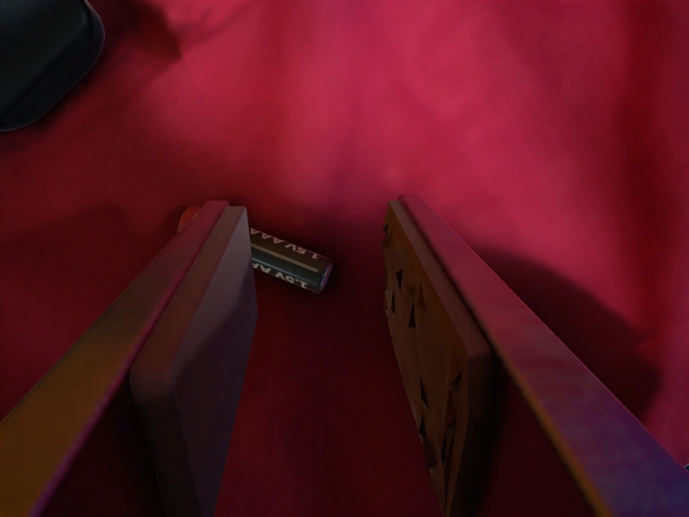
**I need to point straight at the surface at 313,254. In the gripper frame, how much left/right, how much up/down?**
0.1 cm left, 1.4 cm down

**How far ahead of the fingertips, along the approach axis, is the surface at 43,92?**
6.5 cm

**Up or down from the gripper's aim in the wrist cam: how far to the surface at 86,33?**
3.9 cm up

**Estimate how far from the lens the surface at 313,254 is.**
11.3 cm

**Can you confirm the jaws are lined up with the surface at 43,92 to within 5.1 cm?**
No

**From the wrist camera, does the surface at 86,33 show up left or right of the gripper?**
Left

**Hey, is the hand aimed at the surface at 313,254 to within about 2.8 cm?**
Yes

